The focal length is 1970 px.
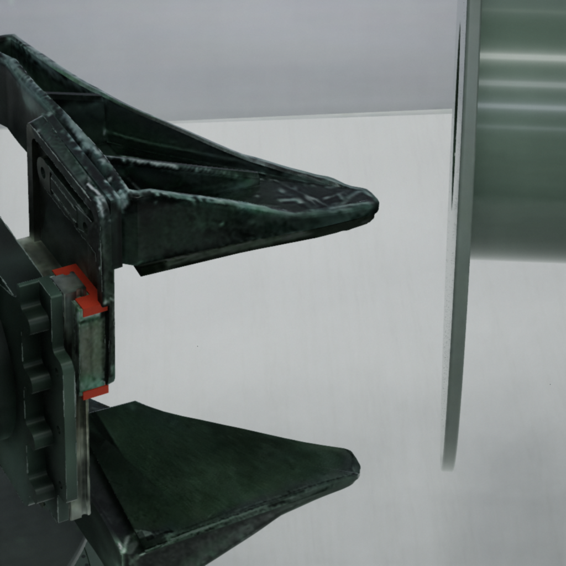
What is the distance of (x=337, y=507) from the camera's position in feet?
2.46

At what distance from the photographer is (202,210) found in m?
0.52

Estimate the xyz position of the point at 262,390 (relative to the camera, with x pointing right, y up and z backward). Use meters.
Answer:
(-0.008, -0.044, -0.801)

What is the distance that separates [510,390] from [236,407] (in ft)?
0.37

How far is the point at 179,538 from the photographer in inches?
22.60

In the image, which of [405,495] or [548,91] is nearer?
[548,91]

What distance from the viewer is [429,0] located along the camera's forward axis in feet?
3.19

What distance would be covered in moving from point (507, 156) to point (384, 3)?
0.46m

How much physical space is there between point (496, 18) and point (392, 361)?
1.012 ft

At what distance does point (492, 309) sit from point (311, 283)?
7.9cm

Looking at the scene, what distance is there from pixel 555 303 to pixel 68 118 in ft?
1.18

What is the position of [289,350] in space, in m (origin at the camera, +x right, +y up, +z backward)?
(0.003, -0.028, -0.821)

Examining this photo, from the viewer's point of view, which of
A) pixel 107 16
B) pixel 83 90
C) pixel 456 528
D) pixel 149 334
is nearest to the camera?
pixel 83 90

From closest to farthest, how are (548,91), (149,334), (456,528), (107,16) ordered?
(548,91)
(456,528)
(149,334)
(107,16)

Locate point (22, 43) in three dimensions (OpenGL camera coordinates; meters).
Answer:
(-0.075, 0.069, -0.569)

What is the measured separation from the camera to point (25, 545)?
0.64m

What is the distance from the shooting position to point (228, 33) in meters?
0.98

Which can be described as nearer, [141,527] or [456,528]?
[141,527]

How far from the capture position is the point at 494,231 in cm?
53.4

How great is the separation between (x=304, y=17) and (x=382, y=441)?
277 millimetres

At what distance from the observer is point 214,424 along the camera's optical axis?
24.14 inches

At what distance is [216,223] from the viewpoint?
51.9 centimetres

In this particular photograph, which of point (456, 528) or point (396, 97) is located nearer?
point (456, 528)
